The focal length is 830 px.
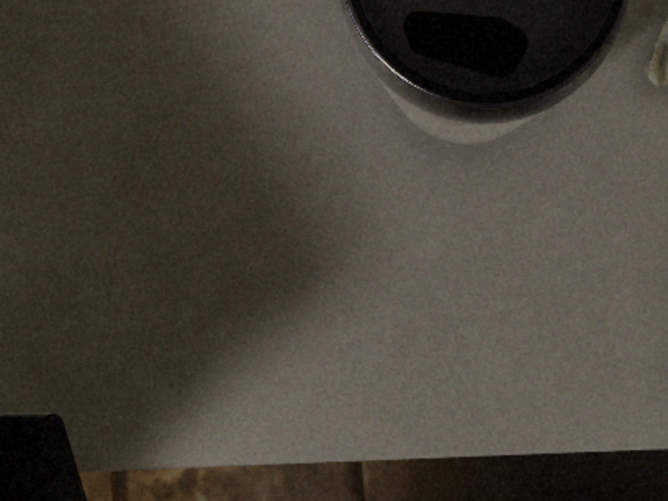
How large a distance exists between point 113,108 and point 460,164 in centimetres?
12.8

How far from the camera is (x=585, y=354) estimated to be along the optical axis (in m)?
0.300

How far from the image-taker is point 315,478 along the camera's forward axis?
110.1cm

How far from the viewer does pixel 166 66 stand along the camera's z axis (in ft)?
1.023

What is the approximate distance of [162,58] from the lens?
0.312 m

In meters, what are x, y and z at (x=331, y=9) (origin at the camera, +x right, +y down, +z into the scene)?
(-0.001, -0.087, 0.301)

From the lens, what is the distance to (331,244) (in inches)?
12.18

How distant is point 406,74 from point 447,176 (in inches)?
6.06

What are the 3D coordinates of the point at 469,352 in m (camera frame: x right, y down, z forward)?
(0.050, 0.038, 0.306)

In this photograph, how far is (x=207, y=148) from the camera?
0.312 meters

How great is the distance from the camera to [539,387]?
30.3cm

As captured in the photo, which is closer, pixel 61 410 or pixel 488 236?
pixel 488 236

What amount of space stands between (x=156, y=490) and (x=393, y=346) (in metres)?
0.902

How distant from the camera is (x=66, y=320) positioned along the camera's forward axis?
0.326 metres

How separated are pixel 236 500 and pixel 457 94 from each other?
1042mm

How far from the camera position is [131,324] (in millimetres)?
322

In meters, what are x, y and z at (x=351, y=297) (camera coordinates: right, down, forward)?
(0.007, 0.017, 0.310)

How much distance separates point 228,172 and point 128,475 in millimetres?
911

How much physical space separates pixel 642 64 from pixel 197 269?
0.586 feet
